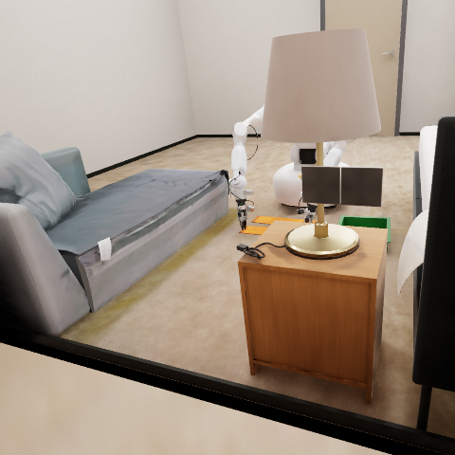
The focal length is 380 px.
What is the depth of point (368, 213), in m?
2.587
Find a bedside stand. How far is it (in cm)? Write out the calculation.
Pixel: (327, 313)
Endpoints: (242, 307), (382, 316)
Size in pixels = √((382 − 242)² + (316 − 307)²) = 140 px
True size ≈ 43.7 cm
Depth = focal length × true size / size in pixels = 380 × 43.7 / 140 = 118.6 cm
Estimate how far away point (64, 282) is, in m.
1.579
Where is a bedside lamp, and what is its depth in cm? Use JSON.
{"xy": [322, 87], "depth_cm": 90.0}
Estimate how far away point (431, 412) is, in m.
1.125
